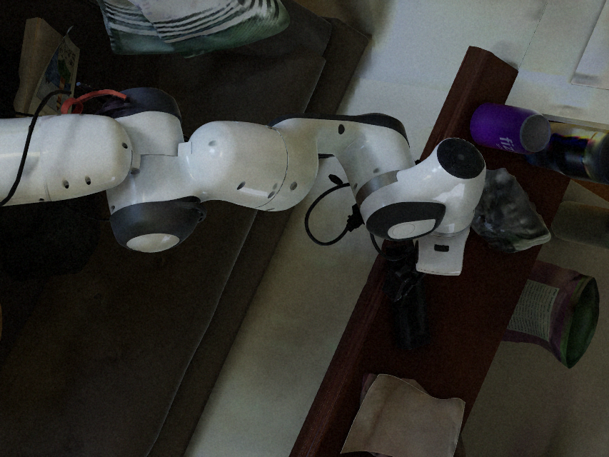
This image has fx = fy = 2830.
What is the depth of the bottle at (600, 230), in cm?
452.8
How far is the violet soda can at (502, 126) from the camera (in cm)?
440.2
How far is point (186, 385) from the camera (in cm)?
443.8
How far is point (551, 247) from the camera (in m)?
4.577
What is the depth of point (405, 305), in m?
4.168
